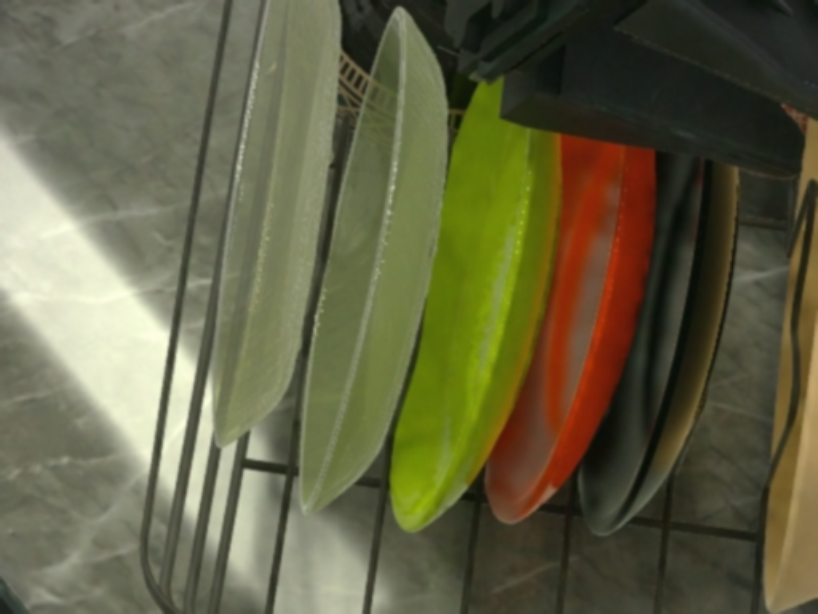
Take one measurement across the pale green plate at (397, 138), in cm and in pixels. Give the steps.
Actual size: about 13.8 cm
Edges: (335, 498), (423, 37)
Size in the image = sqrt((423 - 335)^2 + (498 - 37)^2) = 469 px
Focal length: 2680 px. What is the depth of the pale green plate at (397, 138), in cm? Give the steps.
Distance = focal length * actual size / size in the image = 2680 * 13.8 / 469 = 78.9 cm
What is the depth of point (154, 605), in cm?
85.2
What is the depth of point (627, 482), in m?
0.829
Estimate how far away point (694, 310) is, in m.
0.745
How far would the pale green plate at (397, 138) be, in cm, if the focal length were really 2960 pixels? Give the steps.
Distance = focal length * actual size / size in the image = 2960 * 13.8 / 469 = 87.1 cm
